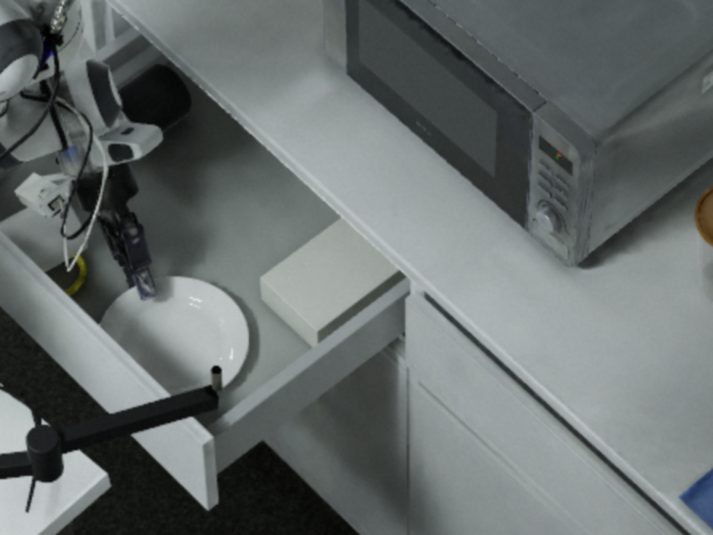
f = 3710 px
What's the z-distance of the silver microwave at (586, 35) from the camera? 14.1 ft
How far apart, point to point, are the silver microwave at (586, 35) and the surface at (439, 428)? 2.0 ft
Could you work out the distance between the surface at (407, 248) and the surface at (224, 342)? 1.0 ft
I want to know how far the surface at (224, 342) is from the camera. 15.0 ft
Can you estimate how far the surface at (238, 352) is from the surface at (120, 174)? 0.9 ft
Give the depth of the surface at (407, 248) relative to the camera. 14.5 ft
What's the z-distance of the surface at (238, 352) from the camera? 15.0 ft
